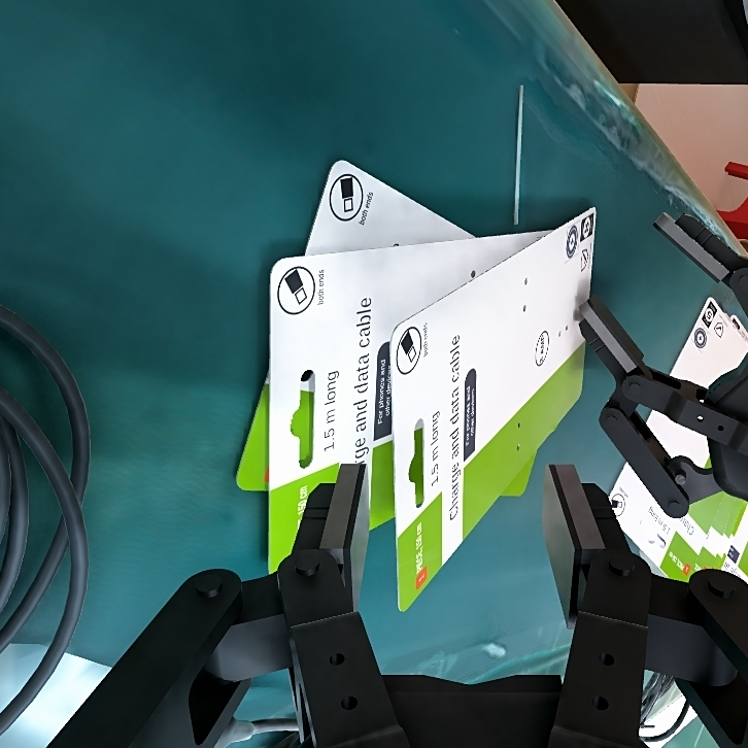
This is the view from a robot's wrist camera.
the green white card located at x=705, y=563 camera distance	19.6 inches
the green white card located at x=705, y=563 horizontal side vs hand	Right
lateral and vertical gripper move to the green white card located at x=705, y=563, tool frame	Right: 7.2 inches, down: 8.7 inches
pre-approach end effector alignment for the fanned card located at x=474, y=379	Right: 0.3 inches, up: 0.1 inches
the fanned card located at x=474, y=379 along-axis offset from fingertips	2.7 inches
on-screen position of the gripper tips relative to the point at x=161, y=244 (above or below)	Below
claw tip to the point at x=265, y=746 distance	5.0 inches
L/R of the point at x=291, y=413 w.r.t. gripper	Left
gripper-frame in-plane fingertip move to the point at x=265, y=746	Left: 2.5 inches, down: 4.3 inches
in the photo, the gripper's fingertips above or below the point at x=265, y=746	Above
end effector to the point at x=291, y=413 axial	1.2 inches
